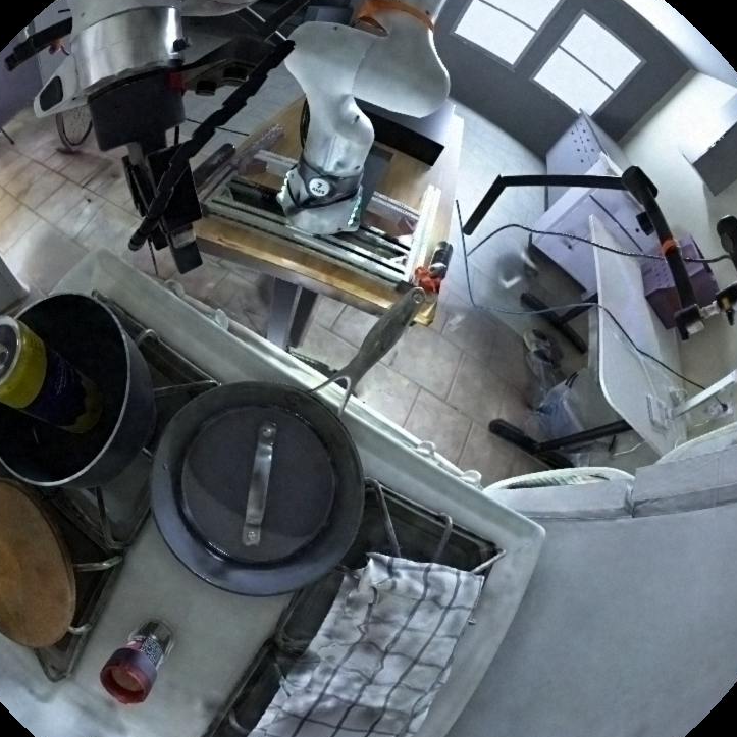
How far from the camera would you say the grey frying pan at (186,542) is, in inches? Estimated at 10 in.
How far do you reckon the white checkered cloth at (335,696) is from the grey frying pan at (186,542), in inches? approx 9 in
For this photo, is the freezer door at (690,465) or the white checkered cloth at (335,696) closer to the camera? The white checkered cloth is the nearer one.
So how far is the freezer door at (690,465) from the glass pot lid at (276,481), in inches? 19 in or so.
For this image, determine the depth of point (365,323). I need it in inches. It's 59 in away.
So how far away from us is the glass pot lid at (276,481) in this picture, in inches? Its depth is about 12 in.
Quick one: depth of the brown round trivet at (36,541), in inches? Somewhere near 7 in.
